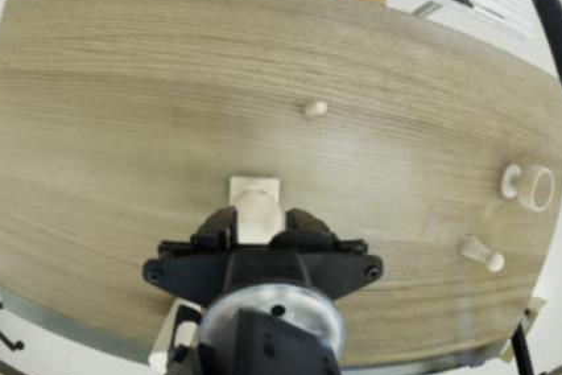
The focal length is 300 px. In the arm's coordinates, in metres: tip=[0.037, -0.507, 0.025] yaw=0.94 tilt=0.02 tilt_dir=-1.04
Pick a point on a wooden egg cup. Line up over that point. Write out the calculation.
Wooden egg cup: pixel (534, 197)
Spot straight below the gripper: (261, 216)
Gap right in the image ≈ 0.314 m
Gap up in the image ≈ -0.011 m (measured in the arm's xy plane; from this camera angle, the point appears above the landing spot)
Image right, in the arm's axes = (cos(yaw), sin(yaw)) = (cos(0.94), sin(0.94)) = (0.590, 0.808)
Image up, in the arm's axes = (-sin(yaw), cos(yaw)) = (-0.808, 0.590)
Move = gap right * image right + gap up * image up = 0.314 * (0.590, 0.808) + (-0.011) * (-0.808, 0.590) = (0.194, 0.247) m
New position = tip + move = (0.037, -0.507) + (0.194, 0.247) = (0.231, -0.260) m
Length of the move = sqrt(0.194^2 + 0.247^2) = 0.314 m
Lined up already (within 0.02 m)? 0.314 >= 0.02, so no
